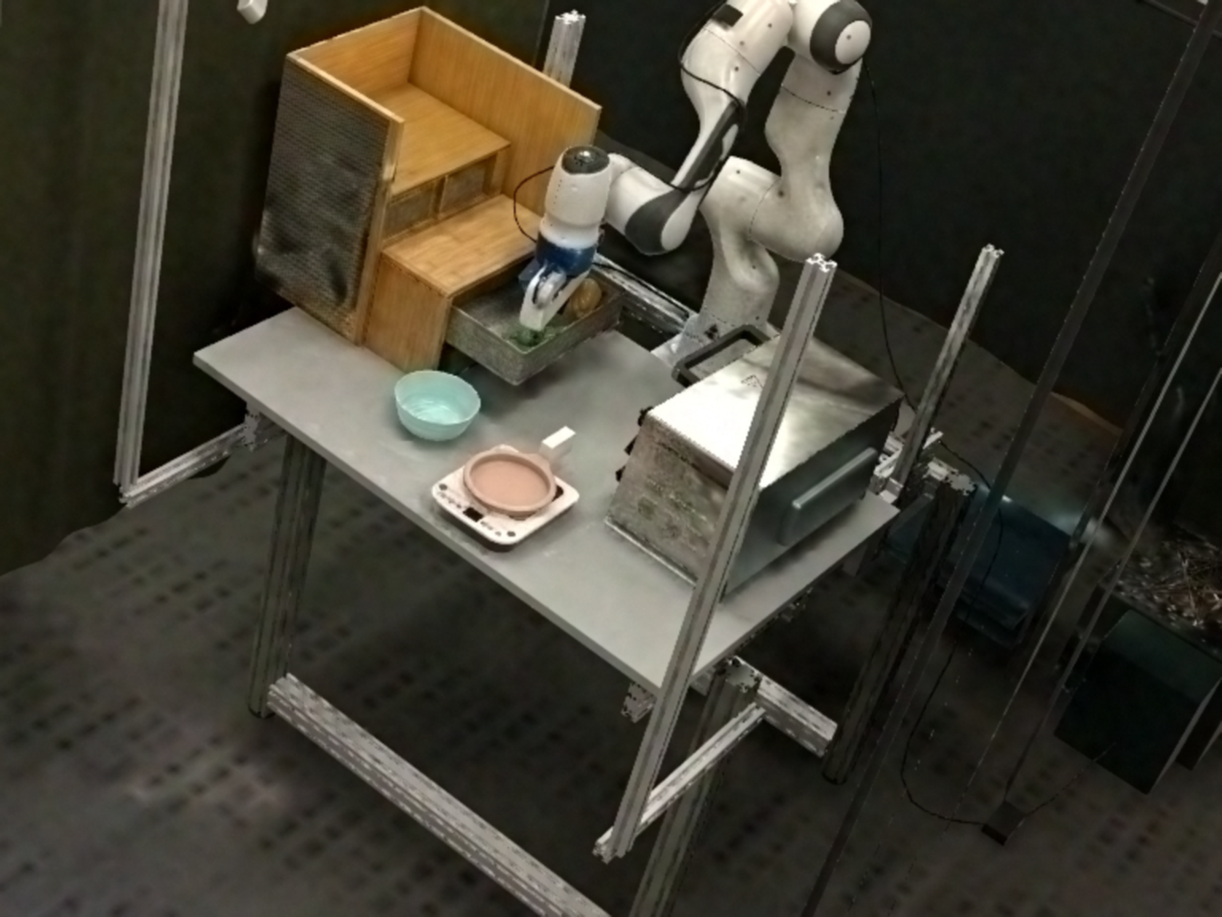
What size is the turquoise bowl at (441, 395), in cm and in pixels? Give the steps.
Real span ≈ 12.9 cm
Edge pixels: (396, 405), (480, 405)
Apparent span = 480 - 396 = 84 px
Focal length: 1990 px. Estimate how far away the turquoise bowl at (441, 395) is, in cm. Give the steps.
Distance = focal length * real span / apparent span = 1990 * 12.9 / 84 = 305.6 cm
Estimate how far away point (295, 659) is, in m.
3.728
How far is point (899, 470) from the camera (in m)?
3.136
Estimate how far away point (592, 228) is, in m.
2.896
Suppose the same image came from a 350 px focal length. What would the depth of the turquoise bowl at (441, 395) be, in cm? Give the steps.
Distance = focal length * real span / apparent span = 350 * 12.9 / 84 = 53.8 cm
